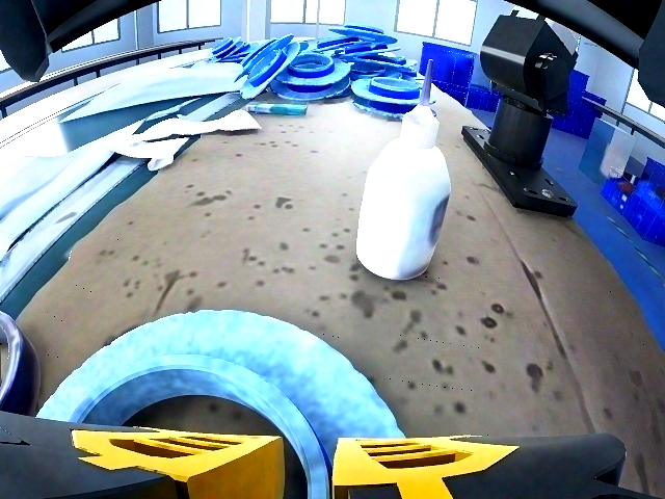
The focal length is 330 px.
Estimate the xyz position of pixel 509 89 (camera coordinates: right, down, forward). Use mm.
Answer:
(181, -163, 273)

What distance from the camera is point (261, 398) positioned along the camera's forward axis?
0.08 metres

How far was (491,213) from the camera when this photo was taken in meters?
0.24

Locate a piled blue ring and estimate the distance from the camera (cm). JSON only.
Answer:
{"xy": [389, 60], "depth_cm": 53.6}

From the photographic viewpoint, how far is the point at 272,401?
0.263ft

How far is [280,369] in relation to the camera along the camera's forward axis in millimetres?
105

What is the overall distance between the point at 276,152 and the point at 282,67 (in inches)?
9.58

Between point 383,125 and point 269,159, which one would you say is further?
point 383,125

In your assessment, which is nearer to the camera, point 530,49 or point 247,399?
point 247,399

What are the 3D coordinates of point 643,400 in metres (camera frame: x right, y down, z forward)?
(0.167, 0.081, 0.104)

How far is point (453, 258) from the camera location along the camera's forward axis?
0.19 metres

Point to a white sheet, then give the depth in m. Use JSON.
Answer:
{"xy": [174, 84], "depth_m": 0.600}

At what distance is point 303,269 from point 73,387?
0.408 ft

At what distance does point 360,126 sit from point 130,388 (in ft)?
1.24

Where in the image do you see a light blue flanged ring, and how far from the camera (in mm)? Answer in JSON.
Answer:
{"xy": [218, 365], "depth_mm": 87}

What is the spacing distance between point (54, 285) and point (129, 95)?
61.2cm

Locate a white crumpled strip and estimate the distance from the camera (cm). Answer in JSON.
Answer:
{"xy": [133, 142], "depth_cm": 28.2}

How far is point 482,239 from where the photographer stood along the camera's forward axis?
20.9 cm

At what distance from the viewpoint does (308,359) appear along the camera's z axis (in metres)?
0.11

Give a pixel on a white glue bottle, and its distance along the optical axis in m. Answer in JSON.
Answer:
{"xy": [421, 205], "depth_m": 0.141}

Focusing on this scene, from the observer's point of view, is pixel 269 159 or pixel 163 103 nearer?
pixel 269 159

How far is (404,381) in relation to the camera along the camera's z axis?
4.86 inches
